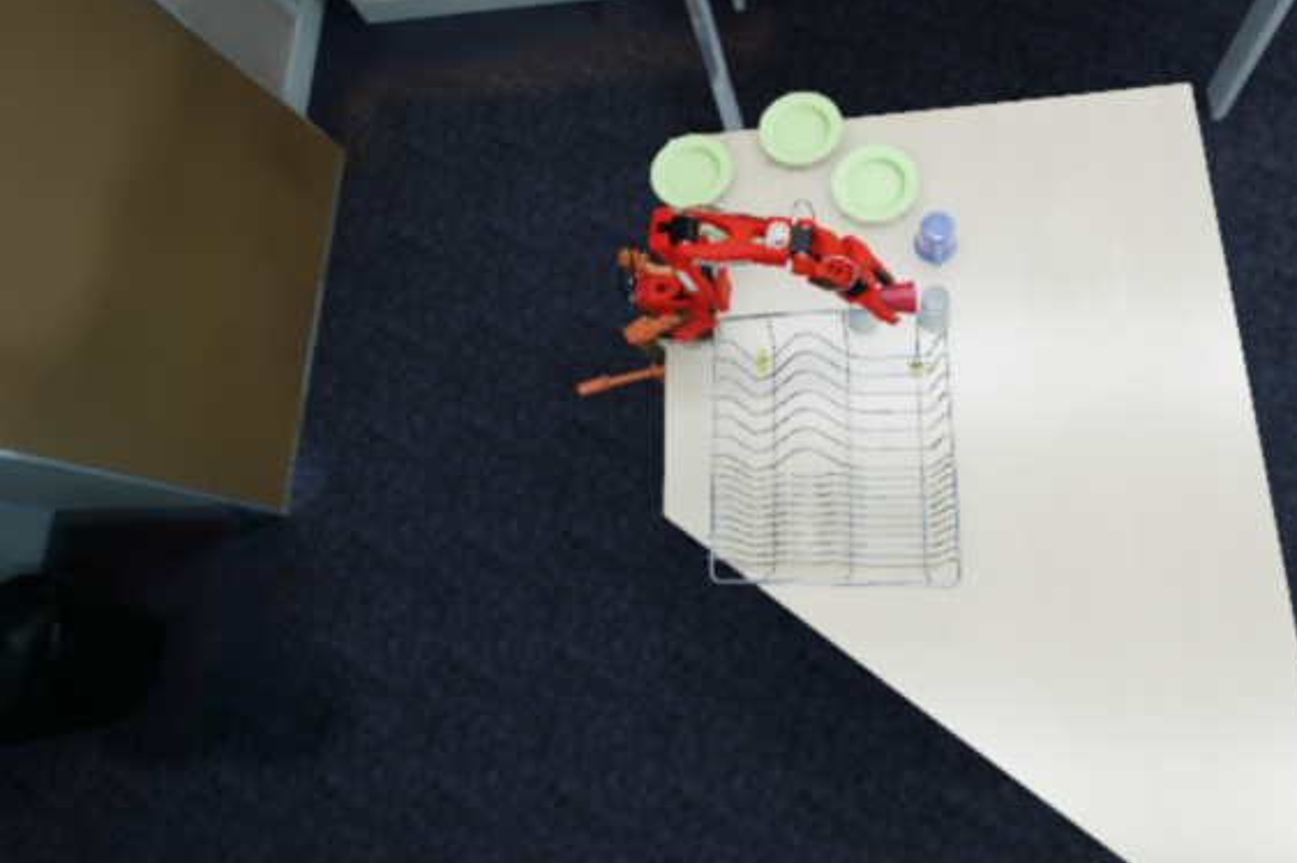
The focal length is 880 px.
What's the actual width of the green plate near x=792, y=141? Answer in metres. Number only.
Answer:
0.13
Not the pixel distance, the real one: how far is the green plate near x=792, y=141 from the purple mug near x=938, y=250? Answer in metres. Number only.
Answer:
0.30
